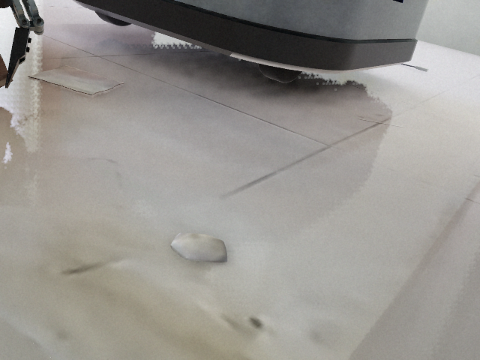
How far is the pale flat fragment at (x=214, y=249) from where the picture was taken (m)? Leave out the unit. 0.317
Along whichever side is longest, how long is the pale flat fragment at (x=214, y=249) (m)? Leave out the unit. 0.036
